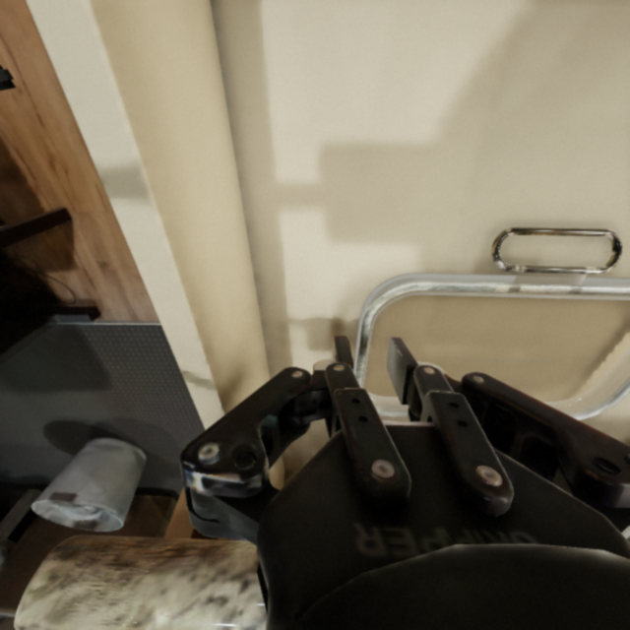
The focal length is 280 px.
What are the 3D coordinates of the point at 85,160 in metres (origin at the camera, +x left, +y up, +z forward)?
(0.643, 0.431, 0.786)

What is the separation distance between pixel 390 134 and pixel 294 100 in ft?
0.144

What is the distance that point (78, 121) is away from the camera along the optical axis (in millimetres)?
61

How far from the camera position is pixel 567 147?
12.6 centimetres

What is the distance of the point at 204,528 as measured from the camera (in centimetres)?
8.0

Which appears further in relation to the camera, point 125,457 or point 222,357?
point 125,457

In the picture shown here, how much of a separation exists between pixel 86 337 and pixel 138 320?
0.273m

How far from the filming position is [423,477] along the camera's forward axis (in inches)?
2.91

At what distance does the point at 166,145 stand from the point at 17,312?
1400 mm

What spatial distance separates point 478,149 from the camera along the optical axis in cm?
12.7

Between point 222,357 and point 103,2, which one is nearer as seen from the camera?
point 103,2

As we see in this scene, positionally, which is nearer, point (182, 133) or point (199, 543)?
point (182, 133)

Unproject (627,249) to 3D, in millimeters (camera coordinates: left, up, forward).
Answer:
(-169, 35, 152)

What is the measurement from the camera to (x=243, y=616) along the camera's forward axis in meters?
0.117

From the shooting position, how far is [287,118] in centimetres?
12.3

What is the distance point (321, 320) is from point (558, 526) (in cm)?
14.0

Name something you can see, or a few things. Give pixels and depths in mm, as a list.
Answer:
- whitish-grey tapered container (96,466): 1484 mm

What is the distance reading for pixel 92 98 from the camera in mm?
59
